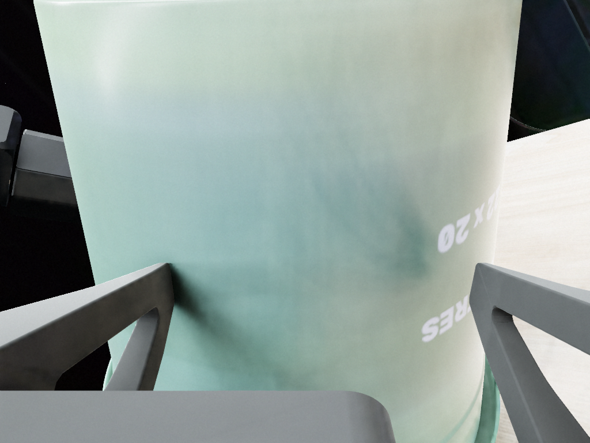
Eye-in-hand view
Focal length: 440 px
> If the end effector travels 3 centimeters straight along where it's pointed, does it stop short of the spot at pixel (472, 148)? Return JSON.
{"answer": false}
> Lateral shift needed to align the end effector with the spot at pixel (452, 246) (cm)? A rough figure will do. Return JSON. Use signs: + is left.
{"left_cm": -4}
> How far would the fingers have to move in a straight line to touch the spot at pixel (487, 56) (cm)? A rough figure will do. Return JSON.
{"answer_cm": 8}
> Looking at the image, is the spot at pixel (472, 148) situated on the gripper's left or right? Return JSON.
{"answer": "right"}
